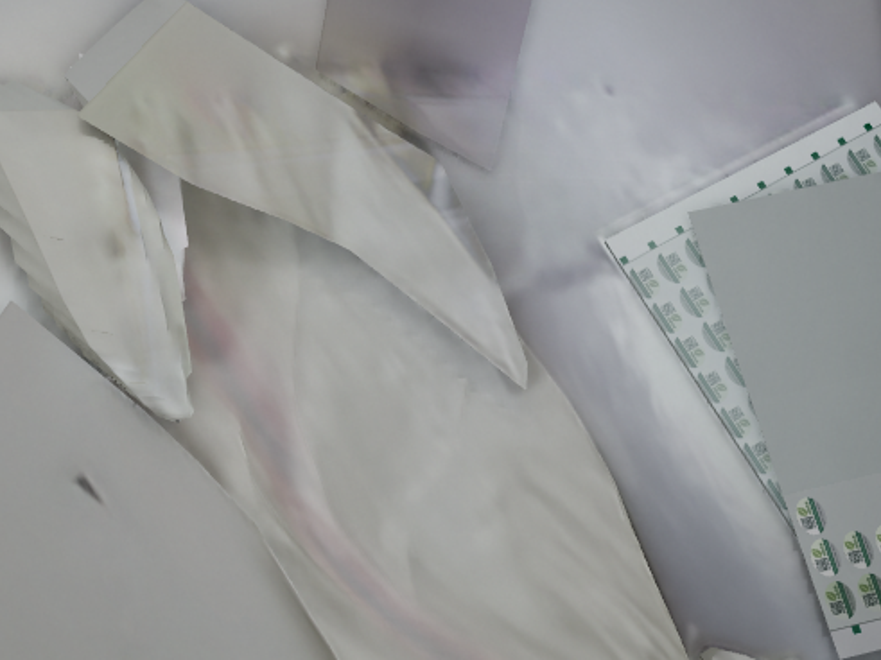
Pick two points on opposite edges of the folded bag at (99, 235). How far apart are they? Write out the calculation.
Physical size ≈ 8.4 cm
Endpoints: (26, 272), (154, 208)
Apparent size = sqrt((154 - 26)^2 + (272 - 208)^2) = 143 px
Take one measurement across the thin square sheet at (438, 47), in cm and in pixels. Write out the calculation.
Physical size ≈ 12.5 cm
Endpoints: (323, 20), (516, 66)
Apparent size = sqrt((516 - 323)^2 + (66 - 20)^2) = 198 px
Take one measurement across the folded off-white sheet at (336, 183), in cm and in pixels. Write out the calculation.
Physical size ≈ 28.5 cm
Endpoints: (100, 39), (498, 282)
Apparent size = sqrt((498 - 100)^2 + (282 - 39)^2) = 466 px
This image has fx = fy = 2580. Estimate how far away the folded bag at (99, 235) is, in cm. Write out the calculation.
Depth = focal length * physical size / apparent size = 2580 * 8.4 / 143 = 151.6 cm
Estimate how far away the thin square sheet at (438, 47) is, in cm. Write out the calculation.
Depth = focal length * physical size / apparent size = 2580 * 12.5 / 198 = 162.9 cm
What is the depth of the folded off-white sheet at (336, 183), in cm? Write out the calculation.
Depth = focal length * physical size / apparent size = 2580 * 28.5 / 466 = 157.8 cm
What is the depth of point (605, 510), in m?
1.514
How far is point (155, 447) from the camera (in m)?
1.476
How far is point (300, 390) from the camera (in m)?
1.524
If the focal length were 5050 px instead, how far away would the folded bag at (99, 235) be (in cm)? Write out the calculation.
Depth = focal length * physical size / apparent size = 5050 * 8.4 / 143 = 296.6 cm
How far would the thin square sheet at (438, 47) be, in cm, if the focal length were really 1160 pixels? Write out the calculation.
Depth = focal length * physical size / apparent size = 1160 * 12.5 / 198 = 73.2 cm
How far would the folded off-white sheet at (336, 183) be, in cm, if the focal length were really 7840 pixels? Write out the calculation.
Depth = focal length * physical size / apparent size = 7840 * 28.5 / 466 = 479.5 cm
